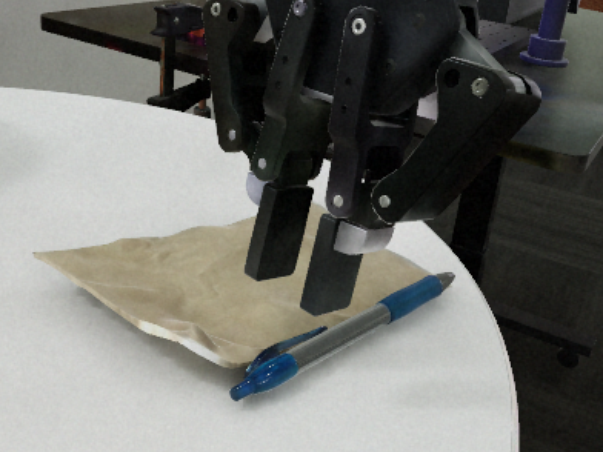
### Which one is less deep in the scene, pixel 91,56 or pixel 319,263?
It looks like pixel 319,263 is nearer.

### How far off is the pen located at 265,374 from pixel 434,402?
My estimate is 6.7 cm.

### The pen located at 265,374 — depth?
About 27.2 cm.

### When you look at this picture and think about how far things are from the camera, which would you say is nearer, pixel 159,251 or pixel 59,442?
I'd say pixel 59,442.

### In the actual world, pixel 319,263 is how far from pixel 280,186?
Somewhere around 3.5 cm.

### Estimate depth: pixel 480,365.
Estimated at 30.4 cm.

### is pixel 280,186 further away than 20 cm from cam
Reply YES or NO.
YES

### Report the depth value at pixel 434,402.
Close to 28.0 cm.

